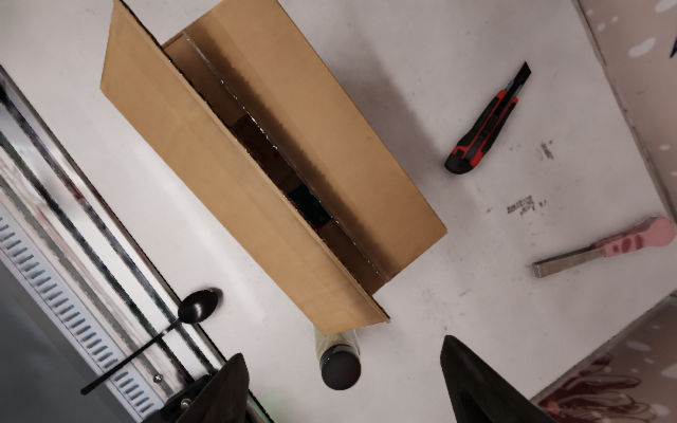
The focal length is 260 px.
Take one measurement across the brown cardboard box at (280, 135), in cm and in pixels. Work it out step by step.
True size: about 12.9 cm
Opposite edges: (203, 205), (339, 82)
Apparent size = sqrt((339 - 203)^2 + (205 - 82)^2) = 183 px
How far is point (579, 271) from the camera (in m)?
0.413
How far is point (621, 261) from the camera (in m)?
0.422
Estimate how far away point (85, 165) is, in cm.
31.4
